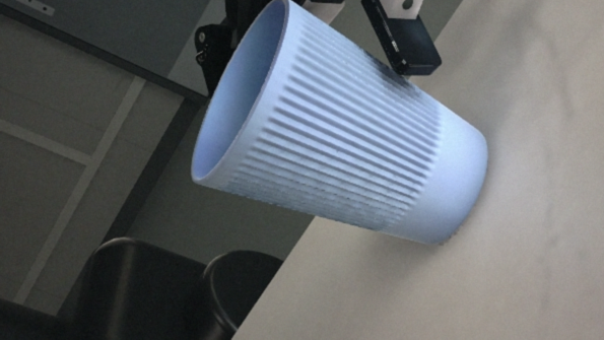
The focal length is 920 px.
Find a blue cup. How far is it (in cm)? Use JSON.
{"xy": [303, 85], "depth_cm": 34.2}
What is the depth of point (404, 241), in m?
0.427
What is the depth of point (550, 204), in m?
0.335
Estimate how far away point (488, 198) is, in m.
0.376
